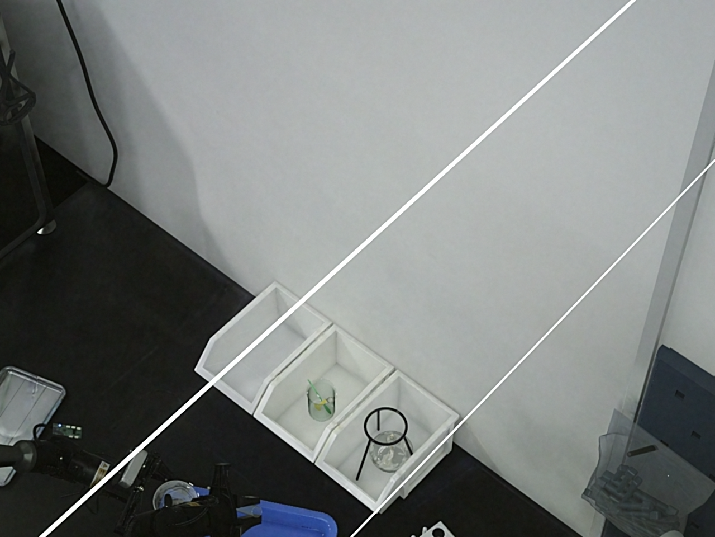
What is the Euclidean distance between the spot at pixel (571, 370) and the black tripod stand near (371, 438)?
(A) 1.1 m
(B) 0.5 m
(B)
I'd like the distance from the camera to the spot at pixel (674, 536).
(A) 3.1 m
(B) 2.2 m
(B)
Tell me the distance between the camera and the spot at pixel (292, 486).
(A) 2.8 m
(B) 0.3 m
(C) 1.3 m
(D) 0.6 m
(A)
